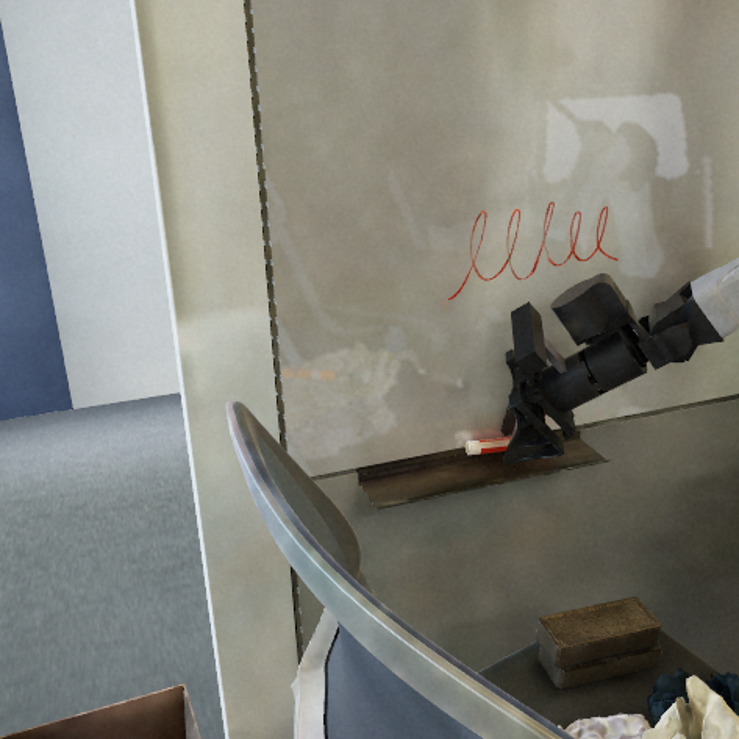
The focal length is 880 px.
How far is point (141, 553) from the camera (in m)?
2.52
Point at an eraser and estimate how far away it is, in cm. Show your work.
Pixel: (608, 625)
Edges: (539, 644), (656, 618)
Size in pixels = √((656 - 539)² + (644 - 618)²) = 120 px
Actual size ≈ 13.2 cm
Depth = focal length × actual size / size in pixels = 880 × 13.2 / 120 = 96.8 cm
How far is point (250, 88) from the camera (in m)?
0.87
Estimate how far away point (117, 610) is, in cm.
228.3
